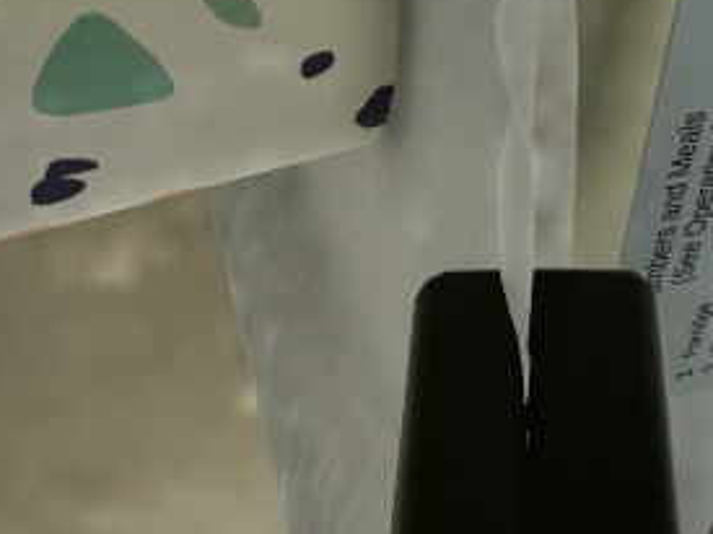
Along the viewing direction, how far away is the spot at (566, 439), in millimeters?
Its depth is about 63 millimeters.

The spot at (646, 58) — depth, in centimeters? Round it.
17 centimeters, roughly.

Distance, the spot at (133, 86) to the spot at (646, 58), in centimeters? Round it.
Somewhere around 6 centimeters.

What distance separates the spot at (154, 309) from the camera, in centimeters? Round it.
The camera is 34 centimeters from the spot at (154, 309).

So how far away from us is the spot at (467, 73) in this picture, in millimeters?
It's 134 millimeters away.

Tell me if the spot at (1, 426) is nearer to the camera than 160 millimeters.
Nope

